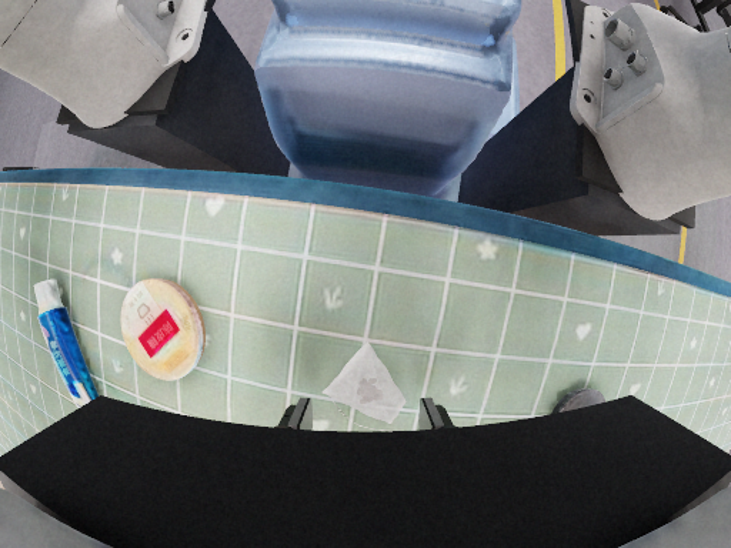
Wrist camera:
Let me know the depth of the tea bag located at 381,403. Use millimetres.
Estimated at 200 millimetres.
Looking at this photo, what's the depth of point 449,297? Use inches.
8.4 inches or so.
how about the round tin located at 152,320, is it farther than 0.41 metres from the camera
no
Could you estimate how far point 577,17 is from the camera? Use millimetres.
Around 181 millimetres.
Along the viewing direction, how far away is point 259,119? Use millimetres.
About 418 millimetres.
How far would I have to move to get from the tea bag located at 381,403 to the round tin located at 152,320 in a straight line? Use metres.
Just about 0.180 metres.
